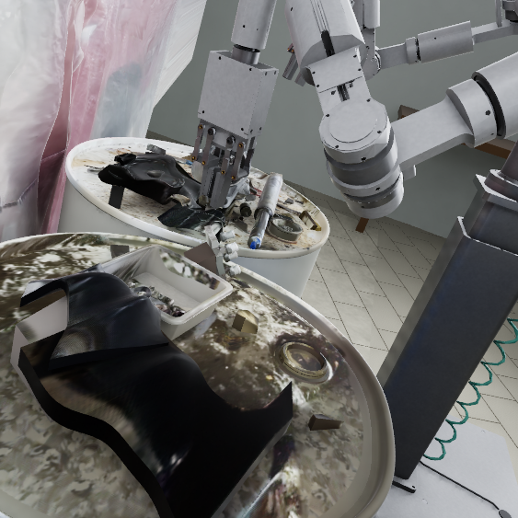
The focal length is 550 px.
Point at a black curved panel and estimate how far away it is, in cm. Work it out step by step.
Position in the image: (144, 382)
Opposite edges: (25, 318), (254, 468)
Apparent size = sqrt((254 - 25)^2 + (468 - 318)^2) = 274 px
True size ≈ 28.0 cm
Distance from the camera = focal length * true size / apparent size = 550 * 28.0 / 274 = 56.2 cm
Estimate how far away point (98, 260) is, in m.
0.84
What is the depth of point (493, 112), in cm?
53.5
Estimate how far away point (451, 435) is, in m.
1.44
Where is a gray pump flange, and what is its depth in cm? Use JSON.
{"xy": [199, 254], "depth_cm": 84.1}
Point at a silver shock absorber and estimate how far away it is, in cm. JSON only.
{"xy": [267, 198], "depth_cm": 119.4}
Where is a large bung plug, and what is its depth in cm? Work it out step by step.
Position in the image: (316, 364)
Opposite edges: (281, 347), (326, 370)
Apparent size = sqrt((326 - 281)^2 + (370 - 347)^2) = 51 px
True size ≈ 6.6 cm
Distance from the camera = focal length * true size / apparent size = 550 * 6.6 / 51 = 71.2 cm
